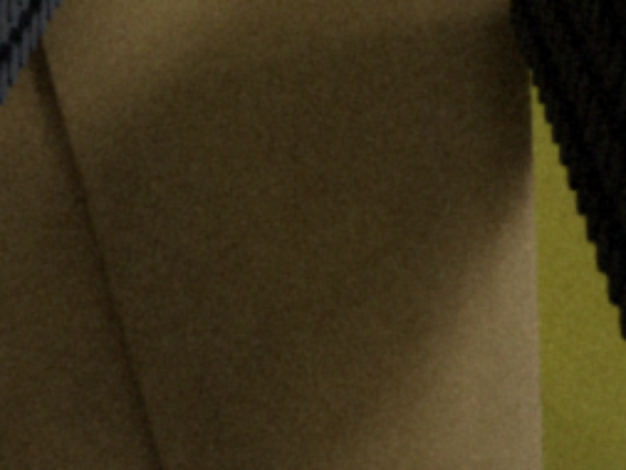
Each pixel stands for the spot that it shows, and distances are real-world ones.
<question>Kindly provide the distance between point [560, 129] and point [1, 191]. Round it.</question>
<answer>approx 4 centimeters</answer>
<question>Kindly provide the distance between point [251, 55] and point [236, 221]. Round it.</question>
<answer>approx 2 centimeters</answer>
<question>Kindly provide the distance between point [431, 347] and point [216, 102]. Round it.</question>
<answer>approx 3 centimeters</answer>
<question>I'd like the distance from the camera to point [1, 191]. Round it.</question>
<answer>Maybe 12 centimeters.</answer>
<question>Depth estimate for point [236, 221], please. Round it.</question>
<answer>It's 11 centimeters away.</answer>
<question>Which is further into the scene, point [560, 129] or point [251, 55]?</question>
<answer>Point [251, 55] is further away.</answer>
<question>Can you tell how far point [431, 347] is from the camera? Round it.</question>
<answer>That's 11 centimeters.</answer>
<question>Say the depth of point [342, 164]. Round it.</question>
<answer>Roughly 12 centimeters.</answer>
